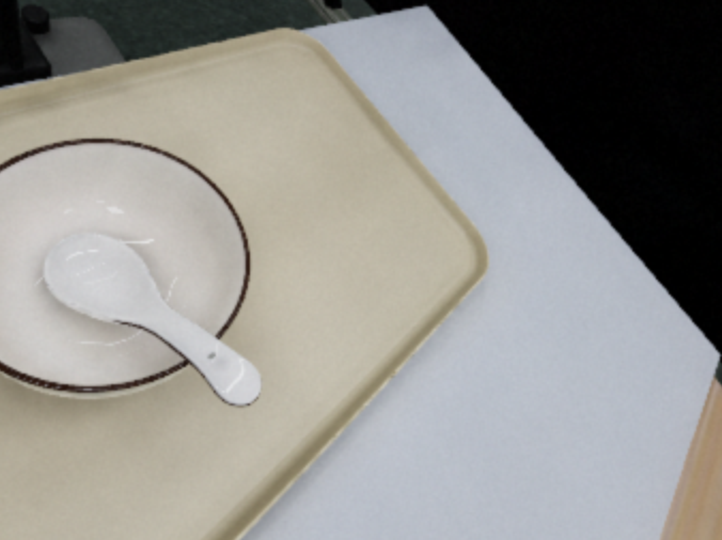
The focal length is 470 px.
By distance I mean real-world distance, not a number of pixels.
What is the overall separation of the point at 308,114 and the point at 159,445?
10.23 inches

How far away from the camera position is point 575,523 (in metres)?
0.338

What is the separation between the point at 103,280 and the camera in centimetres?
23.2

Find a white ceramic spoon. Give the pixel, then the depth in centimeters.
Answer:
(101,280), 23.2 centimeters

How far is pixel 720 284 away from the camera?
4.485 ft

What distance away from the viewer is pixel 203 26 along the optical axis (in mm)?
1166

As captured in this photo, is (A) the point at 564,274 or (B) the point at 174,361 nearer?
(B) the point at 174,361

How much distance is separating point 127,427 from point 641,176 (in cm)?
144.5

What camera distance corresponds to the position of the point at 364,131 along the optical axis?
1.288ft

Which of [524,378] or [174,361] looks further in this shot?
[524,378]

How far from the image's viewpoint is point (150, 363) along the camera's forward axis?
0.223 m

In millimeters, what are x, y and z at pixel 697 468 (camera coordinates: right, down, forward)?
(308, 179, 457)

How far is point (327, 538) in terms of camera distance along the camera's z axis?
25.7 cm

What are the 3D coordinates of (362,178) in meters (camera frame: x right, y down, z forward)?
(0.000, -0.076, 0.369)

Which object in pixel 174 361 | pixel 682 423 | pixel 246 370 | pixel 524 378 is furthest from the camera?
pixel 682 423

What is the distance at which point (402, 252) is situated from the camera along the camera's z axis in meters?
0.358

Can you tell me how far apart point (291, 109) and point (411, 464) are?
27.0 centimetres

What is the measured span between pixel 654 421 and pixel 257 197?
15.11 inches
